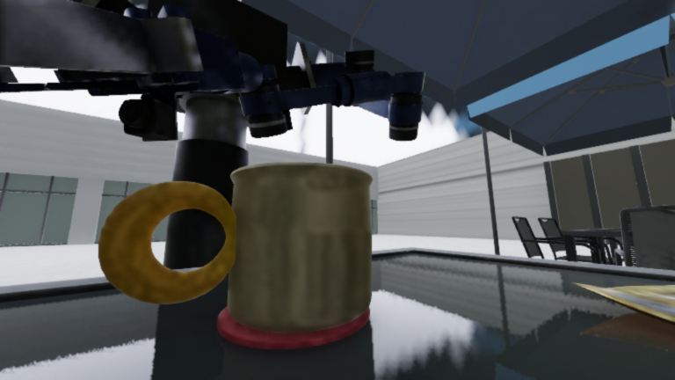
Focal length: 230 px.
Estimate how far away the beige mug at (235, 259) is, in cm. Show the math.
Physical size ≈ 7.7 cm
Edge pixels: (235, 169), (235, 321)
Apparent size = 321 - 169 = 152 px
Depth = focal length · physical size / apparent size = 230 · 7.7 / 152 = 11.7 cm
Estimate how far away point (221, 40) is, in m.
0.189
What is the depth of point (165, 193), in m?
0.096
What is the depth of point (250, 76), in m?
0.282
